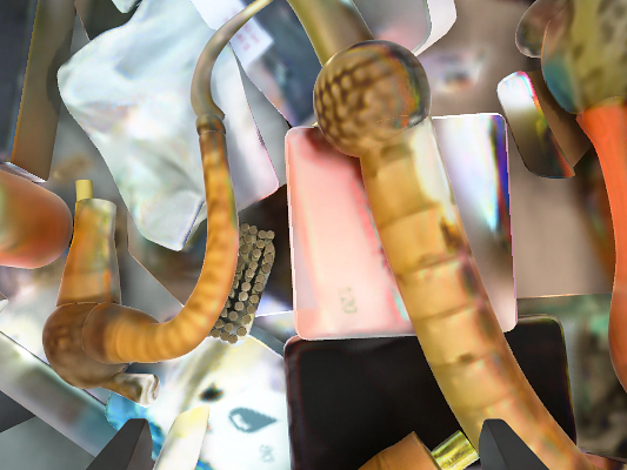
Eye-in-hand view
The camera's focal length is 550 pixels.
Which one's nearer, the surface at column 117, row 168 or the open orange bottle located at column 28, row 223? open orange bottle located at column 28, row 223
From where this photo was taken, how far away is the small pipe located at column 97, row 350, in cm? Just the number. 27
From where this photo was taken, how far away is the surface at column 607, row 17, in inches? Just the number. 11
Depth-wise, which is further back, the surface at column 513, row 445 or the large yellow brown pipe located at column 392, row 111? large yellow brown pipe located at column 392, row 111
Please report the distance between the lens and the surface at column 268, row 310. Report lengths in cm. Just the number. 31
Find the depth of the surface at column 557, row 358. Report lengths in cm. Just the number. 32
